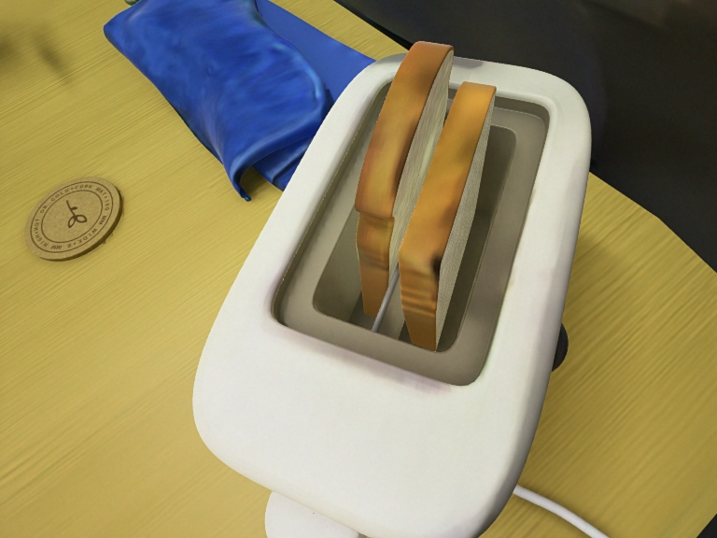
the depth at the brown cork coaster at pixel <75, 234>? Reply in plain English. Maybe 40.4 centimetres.
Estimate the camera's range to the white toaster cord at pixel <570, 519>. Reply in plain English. It's about 25.6 centimetres away.
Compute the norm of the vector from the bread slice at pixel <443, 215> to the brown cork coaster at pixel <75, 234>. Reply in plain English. My estimate is 40.2 centimetres.
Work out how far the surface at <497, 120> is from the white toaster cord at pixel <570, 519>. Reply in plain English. Somewhere around 24.2 centimetres.
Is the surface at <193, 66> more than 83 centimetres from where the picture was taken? nope
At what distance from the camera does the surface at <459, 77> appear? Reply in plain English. It's roughly 21.5 centimetres from the lens.
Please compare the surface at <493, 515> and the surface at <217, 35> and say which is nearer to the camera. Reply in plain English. The surface at <493, 515>, it seems.
